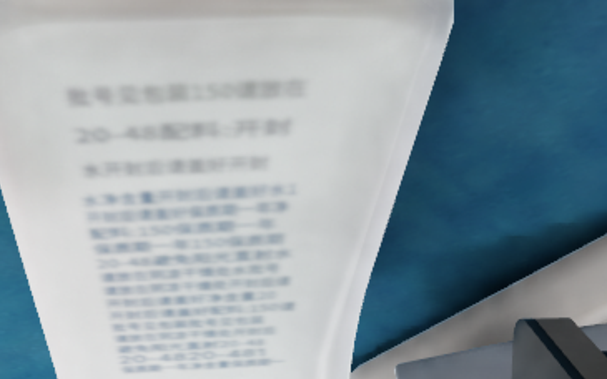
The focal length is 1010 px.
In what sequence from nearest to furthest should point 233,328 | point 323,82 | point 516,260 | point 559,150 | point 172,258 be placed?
point 323,82 < point 172,258 < point 233,328 < point 559,150 < point 516,260

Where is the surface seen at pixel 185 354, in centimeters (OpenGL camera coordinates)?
(-2.2, -3.0, -18.8)

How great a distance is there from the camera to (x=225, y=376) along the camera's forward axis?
7.74 inches

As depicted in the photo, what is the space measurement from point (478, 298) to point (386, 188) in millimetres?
128

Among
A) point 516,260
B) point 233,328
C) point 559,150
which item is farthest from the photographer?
point 516,260

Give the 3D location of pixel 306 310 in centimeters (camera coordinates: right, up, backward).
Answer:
(0.0, -2.1, -17.6)

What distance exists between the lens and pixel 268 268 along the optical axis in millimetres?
164

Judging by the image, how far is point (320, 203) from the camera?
0.149 metres

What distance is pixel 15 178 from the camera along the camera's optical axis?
139 mm

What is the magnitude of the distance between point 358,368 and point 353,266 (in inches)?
5.26

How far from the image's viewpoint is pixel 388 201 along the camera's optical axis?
0.500 feet

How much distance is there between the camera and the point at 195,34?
118mm

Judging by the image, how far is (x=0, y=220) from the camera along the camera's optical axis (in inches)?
8.80

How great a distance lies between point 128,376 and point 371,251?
2.33 inches

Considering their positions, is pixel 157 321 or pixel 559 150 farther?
pixel 559 150

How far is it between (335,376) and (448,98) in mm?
58

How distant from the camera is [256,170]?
0.141 m

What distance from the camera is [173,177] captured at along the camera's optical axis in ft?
0.463

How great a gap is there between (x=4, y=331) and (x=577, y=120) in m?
0.155

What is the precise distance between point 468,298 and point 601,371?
13.9 cm

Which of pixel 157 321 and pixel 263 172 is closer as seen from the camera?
pixel 263 172

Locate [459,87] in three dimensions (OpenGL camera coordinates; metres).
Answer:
(0.030, 0.020, -0.198)

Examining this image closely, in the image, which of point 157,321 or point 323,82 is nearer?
point 323,82
